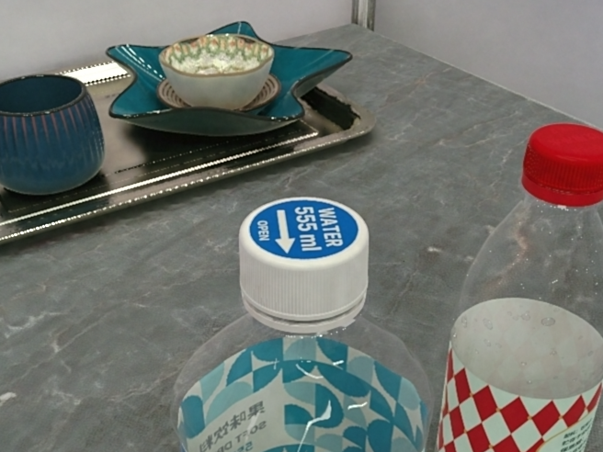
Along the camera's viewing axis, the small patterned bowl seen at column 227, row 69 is 68.1 centimetres out.
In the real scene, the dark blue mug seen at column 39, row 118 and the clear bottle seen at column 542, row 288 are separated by 37.6 centimetres, point to point.
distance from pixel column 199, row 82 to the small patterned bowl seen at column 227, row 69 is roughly 8.1 centimetres
